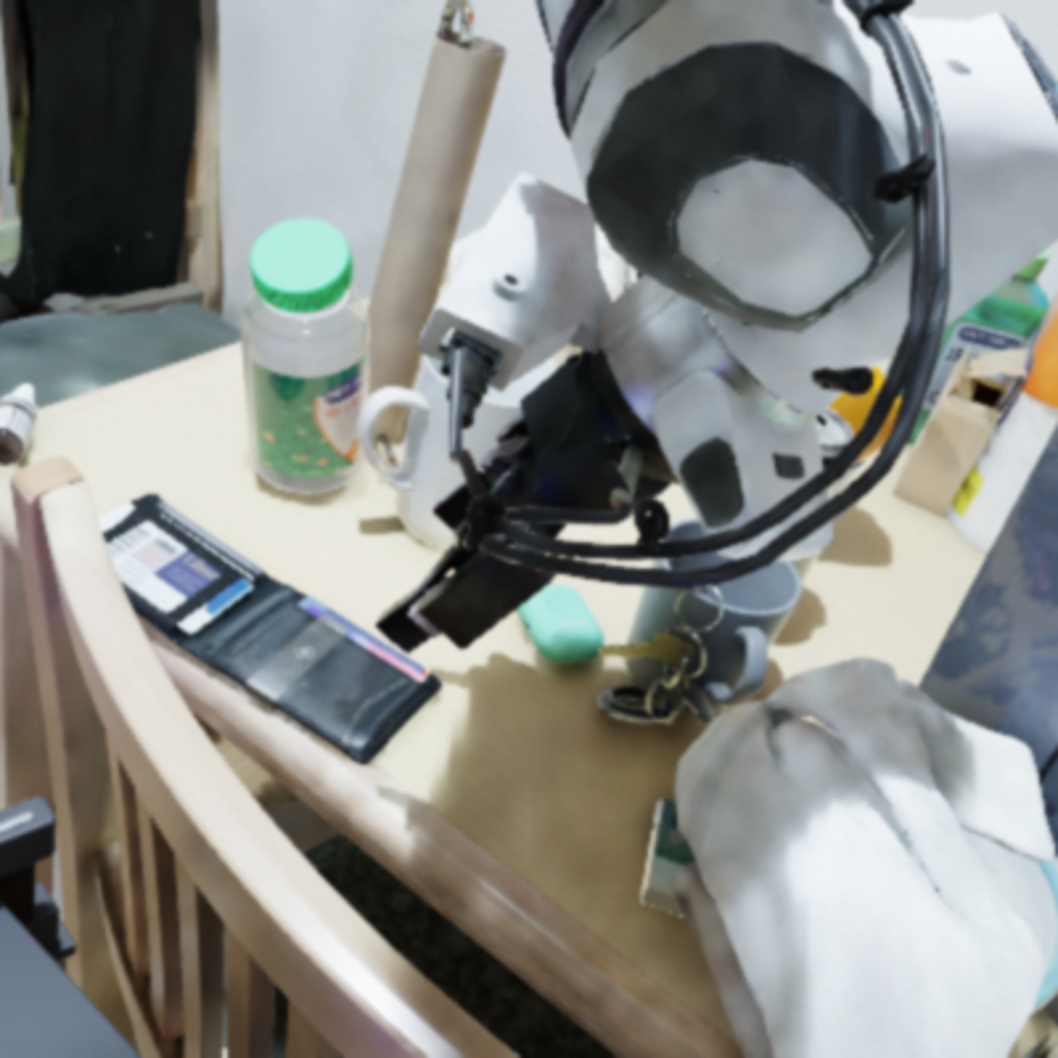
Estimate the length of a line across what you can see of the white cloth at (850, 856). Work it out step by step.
Actual span ~ 16.6 cm
Endpoints: (695, 856), (1052, 856)
Apparent span = 1052 - 695 = 357 px
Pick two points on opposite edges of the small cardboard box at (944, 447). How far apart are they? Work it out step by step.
Actual span ~ 14.7 cm
Endpoints: (910, 505), (1004, 349)
Apparent span = sqrt((1004 - 910)**2 + (505 - 349)**2) = 182 px
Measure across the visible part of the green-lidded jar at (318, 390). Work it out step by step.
Actual span ~ 7.7 cm
Endpoints: (244, 390), (366, 390)
Apparent span = 366 - 244 = 122 px
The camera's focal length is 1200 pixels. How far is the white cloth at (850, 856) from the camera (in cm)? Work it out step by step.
Distance = focal length * actual span / apparent span = 1200 * 16.6 / 357 = 55.8 cm
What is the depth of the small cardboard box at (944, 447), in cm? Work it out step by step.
Distance = focal length * actual span / apparent span = 1200 * 14.7 / 182 = 96.9 cm
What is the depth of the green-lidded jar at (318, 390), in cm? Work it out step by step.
Distance = focal length * actual span / apparent span = 1200 * 7.7 / 122 = 75.7 cm
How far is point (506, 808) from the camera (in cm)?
63.9
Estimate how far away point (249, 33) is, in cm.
167.4
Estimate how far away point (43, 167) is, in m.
1.41
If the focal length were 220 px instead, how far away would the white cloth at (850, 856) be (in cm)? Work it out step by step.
Distance = focal length * actual span / apparent span = 220 * 16.6 / 357 = 10.2 cm
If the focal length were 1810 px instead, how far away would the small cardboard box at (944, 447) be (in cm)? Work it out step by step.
Distance = focal length * actual span / apparent span = 1810 * 14.7 / 182 = 146.2 cm
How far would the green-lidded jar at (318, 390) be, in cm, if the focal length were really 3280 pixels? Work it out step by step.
Distance = focal length * actual span / apparent span = 3280 * 7.7 / 122 = 207.0 cm
